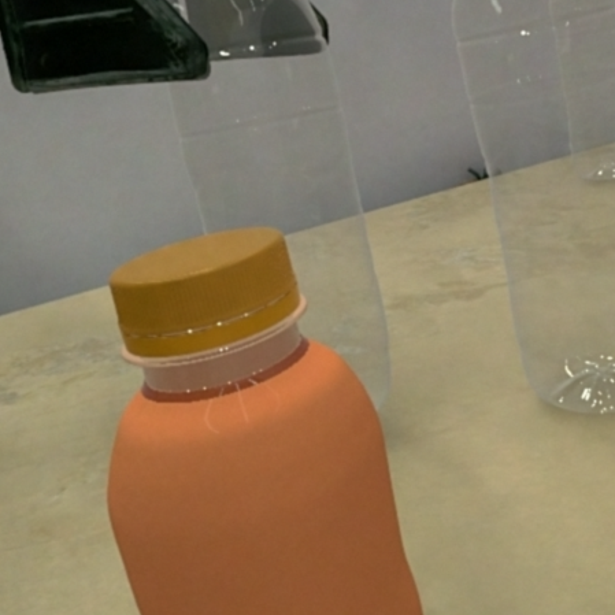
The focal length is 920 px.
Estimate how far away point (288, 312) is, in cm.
20.1
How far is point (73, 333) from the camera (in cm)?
61.3
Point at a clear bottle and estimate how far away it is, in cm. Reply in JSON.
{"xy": [599, 247], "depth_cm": 32.3}
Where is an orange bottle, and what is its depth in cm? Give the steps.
Location: (244, 412)
Edges: (108, 511), (386, 449)
Size in the image = √((386 - 108)² + (511 - 449)²) = 285 px
Real size ≈ 6.1 cm
Depth = focal length × real size / size in the image = 920 × 6.1 / 285 = 19.7 cm
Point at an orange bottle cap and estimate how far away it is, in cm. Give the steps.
Location: (225, 271)
Edges: (115, 306), (290, 256)
Size in the image = √((290 - 115)² + (306 - 256)²) = 182 px
Real size ≈ 3.8 cm
Depth = focal length × real size / size in the image = 920 × 3.8 / 182 = 19.2 cm
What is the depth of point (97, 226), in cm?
76.3
